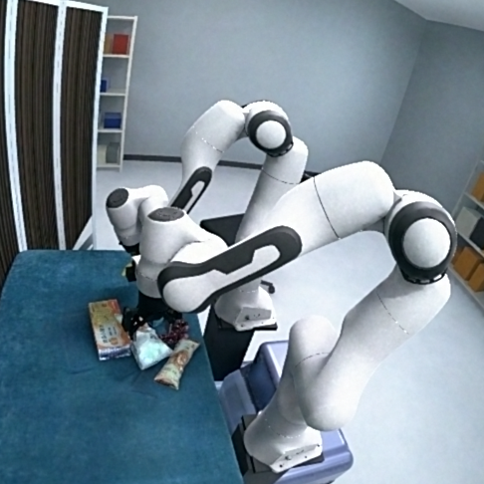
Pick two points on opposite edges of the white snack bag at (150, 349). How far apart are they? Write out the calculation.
True span ~ 11.4 cm
Edges: (140, 330), (158, 362)
Span in the image = sqrt((158 - 140)**2 + (362 - 330)**2) = 37 px
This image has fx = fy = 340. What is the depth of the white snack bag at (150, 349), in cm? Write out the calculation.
Distance from the camera = focal length * true span / span in the image = 340 * 11.4 / 37 = 104.8 cm
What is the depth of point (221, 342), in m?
1.22
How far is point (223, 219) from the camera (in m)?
2.28
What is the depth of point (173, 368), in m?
0.96
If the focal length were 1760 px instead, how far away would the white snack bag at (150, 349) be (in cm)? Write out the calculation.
Distance from the camera = focal length * true span / span in the image = 1760 * 11.4 / 37 = 542.3 cm
